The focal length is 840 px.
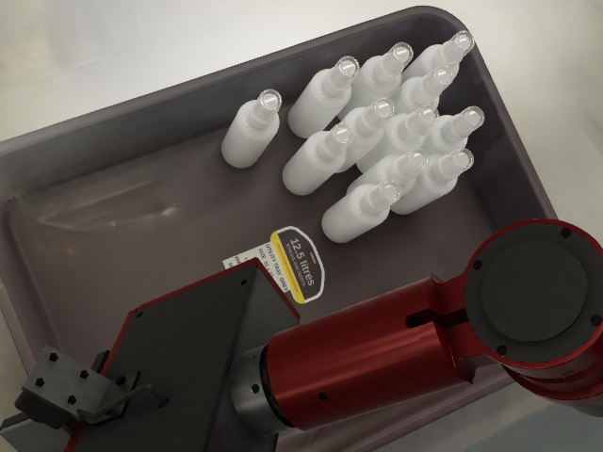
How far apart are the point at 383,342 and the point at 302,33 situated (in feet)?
2.03

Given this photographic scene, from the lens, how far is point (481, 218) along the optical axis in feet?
2.92

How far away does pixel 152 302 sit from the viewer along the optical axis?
17.30 inches

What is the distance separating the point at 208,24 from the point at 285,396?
603 millimetres

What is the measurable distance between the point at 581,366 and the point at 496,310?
0.04 metres

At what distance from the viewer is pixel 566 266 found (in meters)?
0.30

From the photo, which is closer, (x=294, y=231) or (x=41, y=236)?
(x=41, y=236)

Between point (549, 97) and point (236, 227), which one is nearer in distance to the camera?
point (236, 227)

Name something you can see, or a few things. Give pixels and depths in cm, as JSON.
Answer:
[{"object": "white spray bottle", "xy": [234, 150], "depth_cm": 79.3}]

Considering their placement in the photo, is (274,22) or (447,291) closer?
(447,291)

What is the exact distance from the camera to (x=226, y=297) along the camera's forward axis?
40.0 centimetres

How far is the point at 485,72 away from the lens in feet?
2.71

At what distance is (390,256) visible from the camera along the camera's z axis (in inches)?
33.87

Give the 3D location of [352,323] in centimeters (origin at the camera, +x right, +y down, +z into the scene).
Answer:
(2.0, 3.8, 32.9)

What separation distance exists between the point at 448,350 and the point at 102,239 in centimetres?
54.1

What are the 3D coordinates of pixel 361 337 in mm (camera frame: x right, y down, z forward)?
(23, 43, 323)

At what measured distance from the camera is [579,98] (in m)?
0.95

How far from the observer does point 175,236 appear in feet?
2.67
